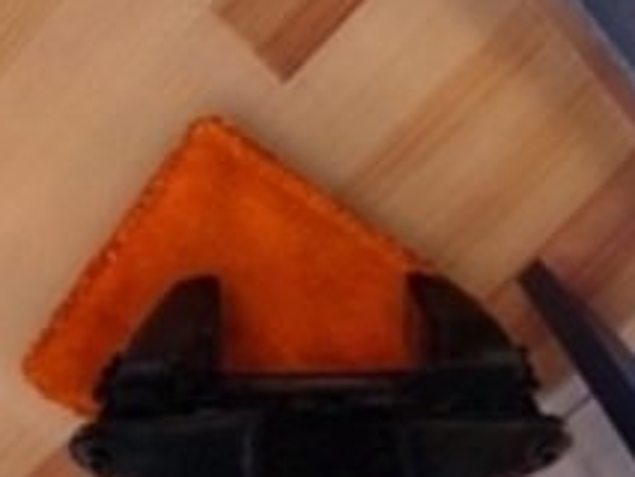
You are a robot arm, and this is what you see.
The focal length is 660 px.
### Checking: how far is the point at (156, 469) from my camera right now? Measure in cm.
12.5 centimeters

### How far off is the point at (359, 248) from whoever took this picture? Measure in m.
0.182 meters

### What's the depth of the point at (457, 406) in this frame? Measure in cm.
14.4 centimeters

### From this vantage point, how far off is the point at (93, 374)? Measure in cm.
17.8 centimeters

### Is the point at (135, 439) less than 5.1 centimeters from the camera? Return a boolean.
false

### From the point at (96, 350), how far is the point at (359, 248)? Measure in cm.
7.9 centimeters

